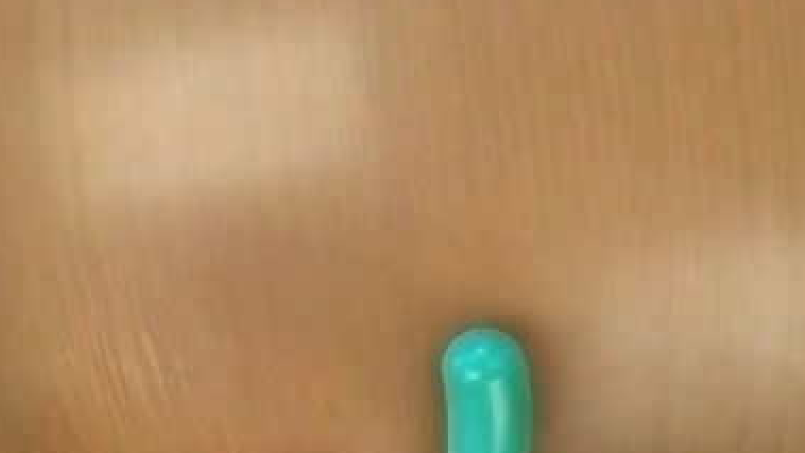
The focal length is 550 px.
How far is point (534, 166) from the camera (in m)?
0.151
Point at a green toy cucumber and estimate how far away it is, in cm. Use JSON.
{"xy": [491, 437], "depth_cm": 13.9}
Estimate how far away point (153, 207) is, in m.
0.155
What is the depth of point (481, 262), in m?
0.157
